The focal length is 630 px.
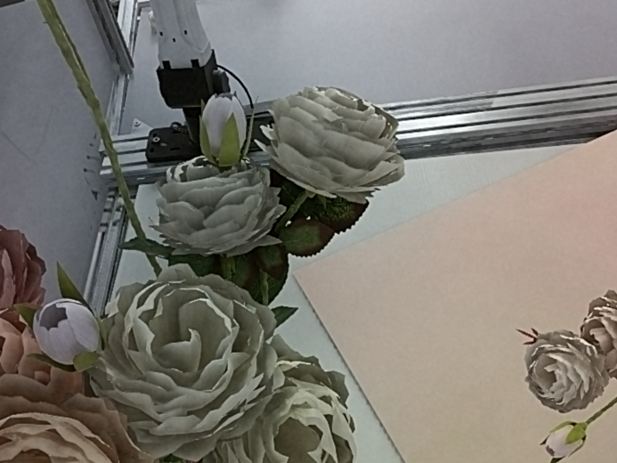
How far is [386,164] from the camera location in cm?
29.4

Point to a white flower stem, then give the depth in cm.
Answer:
[352, 134], 28.5 cm

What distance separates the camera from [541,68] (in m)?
1.023

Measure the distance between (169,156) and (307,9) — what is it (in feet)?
1.609

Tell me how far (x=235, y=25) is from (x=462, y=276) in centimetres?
73.7

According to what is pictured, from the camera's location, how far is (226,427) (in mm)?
208

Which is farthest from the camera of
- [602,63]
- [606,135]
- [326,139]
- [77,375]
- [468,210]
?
[602,63]

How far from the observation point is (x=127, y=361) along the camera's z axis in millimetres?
218

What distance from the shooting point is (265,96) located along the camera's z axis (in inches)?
41.76

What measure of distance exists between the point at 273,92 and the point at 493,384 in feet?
2.041

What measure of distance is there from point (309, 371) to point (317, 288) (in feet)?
1.739

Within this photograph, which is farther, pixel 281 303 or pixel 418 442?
pixel 281 303

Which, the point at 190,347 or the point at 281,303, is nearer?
the point at 190,347

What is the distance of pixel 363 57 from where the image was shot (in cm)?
110.4

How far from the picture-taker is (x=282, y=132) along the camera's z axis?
0.290m

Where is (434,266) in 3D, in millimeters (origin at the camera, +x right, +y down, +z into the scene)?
(154, 43, 773)

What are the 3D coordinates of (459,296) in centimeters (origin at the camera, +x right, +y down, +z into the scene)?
(17.8, 7.6, 73.9)

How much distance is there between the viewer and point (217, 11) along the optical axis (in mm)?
1280
